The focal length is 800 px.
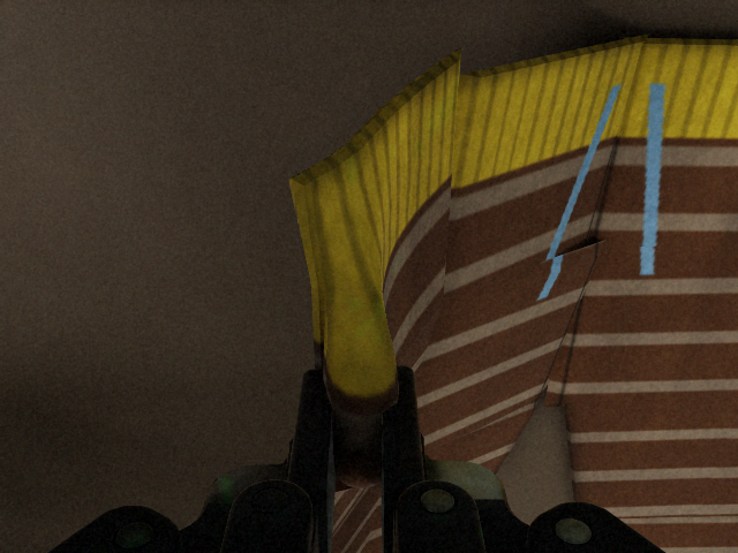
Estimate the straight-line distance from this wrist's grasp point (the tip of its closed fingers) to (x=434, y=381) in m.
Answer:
0.12

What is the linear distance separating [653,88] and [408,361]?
0.389 ft

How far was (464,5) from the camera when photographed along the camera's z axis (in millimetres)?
246

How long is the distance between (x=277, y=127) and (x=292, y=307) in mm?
75

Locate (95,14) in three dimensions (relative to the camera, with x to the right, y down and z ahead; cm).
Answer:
(-8.3, -8.0, 24.4)

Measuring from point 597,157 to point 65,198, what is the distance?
18.3 centimetres

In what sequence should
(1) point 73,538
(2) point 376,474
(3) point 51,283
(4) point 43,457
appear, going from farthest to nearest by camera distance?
1. (4) point 43,457
2. (3) point 51,283
3. (2) point 376,474
4. (1) point 73,538

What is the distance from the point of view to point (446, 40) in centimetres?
25.2

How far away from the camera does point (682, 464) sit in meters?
0.36

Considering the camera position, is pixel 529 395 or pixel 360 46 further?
pixel 529 395

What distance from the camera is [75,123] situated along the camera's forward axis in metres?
0.26

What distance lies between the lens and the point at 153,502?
37.4 centimetres

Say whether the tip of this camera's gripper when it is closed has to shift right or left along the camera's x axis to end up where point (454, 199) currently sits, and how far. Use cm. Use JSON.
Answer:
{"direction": "right", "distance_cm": 2.6}

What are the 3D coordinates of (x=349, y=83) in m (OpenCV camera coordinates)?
(-0.006, -0.063, 0.259)

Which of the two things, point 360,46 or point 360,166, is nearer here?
point 360,166

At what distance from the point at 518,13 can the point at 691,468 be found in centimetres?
22.9

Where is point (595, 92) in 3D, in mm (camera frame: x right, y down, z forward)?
(69, -56, 244)

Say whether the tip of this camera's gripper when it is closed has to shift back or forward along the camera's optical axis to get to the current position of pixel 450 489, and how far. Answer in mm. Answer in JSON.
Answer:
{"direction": "back", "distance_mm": 43}

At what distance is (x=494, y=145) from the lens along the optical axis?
0.731 feet

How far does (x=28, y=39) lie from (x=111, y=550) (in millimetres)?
192

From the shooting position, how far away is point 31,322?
12.23 inches

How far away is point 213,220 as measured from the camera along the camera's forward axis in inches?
11.30

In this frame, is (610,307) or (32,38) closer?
(32,38)

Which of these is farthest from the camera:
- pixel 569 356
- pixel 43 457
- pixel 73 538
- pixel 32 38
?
pixel 43 457

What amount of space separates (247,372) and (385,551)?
8.18 inches

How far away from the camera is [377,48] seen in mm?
253

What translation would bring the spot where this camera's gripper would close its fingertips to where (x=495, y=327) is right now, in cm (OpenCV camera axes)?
(4.6, -0.8, 11.8)
